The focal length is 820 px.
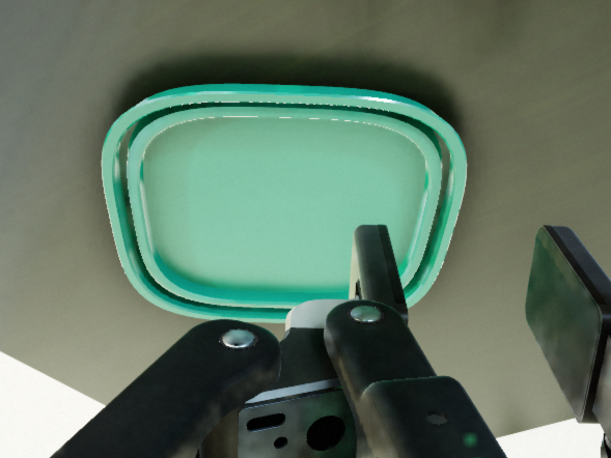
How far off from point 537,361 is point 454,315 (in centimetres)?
4.3

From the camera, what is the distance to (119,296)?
0.252m

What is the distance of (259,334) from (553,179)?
0.119 meters

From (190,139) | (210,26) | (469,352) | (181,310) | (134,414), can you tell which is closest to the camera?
(134,414)

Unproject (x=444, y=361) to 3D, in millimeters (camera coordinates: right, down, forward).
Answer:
(48, 46, 280)

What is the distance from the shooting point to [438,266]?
0.735 feet

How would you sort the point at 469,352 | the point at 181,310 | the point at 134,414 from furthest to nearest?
the point at 469,352 > the point at 181,310 > the point at 134,414

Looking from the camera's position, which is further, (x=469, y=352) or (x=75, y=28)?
(x=469, y=352)

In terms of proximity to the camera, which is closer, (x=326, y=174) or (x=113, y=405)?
(x=113, y=405)

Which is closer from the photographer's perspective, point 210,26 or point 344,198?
point 210,26

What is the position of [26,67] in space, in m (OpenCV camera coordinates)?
(-0.062, -0.036, 0.181)

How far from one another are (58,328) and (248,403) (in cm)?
17.3

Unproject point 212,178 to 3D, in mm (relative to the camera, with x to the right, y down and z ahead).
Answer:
(-23, -13, 205)

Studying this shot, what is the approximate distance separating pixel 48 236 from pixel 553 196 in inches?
5.43

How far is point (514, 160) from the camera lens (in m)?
0.201

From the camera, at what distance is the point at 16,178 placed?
21.0 cm

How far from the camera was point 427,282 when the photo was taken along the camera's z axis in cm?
23.0

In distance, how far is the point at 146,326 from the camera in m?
0.265

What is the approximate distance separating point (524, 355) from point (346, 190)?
0.354 ft

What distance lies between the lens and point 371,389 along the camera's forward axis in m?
0.097

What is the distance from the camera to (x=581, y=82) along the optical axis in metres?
0.181

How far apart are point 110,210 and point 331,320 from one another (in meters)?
0.105

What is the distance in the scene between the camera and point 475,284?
0.800 ft
